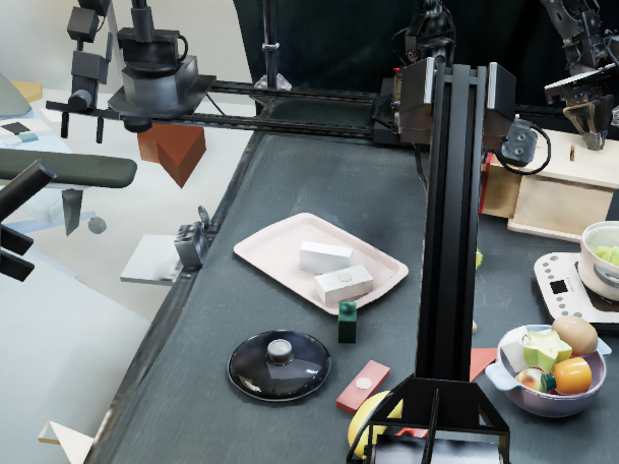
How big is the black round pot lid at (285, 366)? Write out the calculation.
True span: about 11.8 cm
Edge pixels: (227, 366), (331, 366)
Span in the image = 331 - 227 = 104 px
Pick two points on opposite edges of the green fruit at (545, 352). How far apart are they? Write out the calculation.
True span: about 4.5 cm
Edge pixels: (539, 368), (554, 331)
Span in the image = sqrt((554 - 539)^2 + (368 - 331)^2) = 40 px
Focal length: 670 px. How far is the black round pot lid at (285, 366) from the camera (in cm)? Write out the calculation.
Distance from the camera = focal length * true span / span in the image = 670 * 11.8 / 104 = 76.0 cm
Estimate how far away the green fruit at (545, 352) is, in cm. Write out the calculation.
Distance from the camera = focal length * true span / span in the image = 670 * 4.5 / 40 = 75.4 cm
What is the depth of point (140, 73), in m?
1.26
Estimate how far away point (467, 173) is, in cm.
53.0
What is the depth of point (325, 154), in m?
1.23
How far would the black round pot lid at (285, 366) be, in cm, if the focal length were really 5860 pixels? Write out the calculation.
Distance from the camera = focal length * true span / span in the image = 5860 * 11.8 / 104 = 664.9 cm
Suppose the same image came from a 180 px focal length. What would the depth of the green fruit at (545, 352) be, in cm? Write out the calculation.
Distance from the camera = focal length * true span / span in the image = 180 * 4.5 / 40 = 20.2 cm
